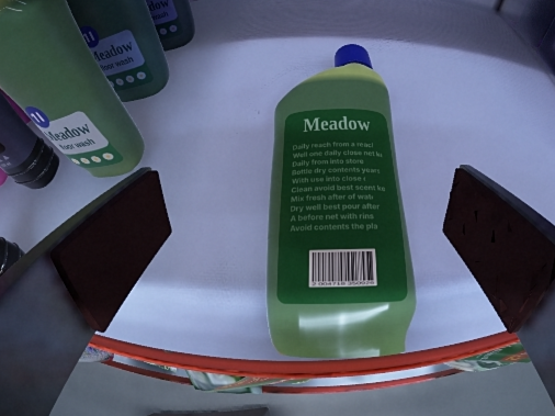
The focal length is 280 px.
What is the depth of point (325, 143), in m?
0.156
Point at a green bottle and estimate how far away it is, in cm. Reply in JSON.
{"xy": [332, 245], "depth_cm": 13.2}
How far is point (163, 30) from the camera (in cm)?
25.6
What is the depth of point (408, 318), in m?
0.120
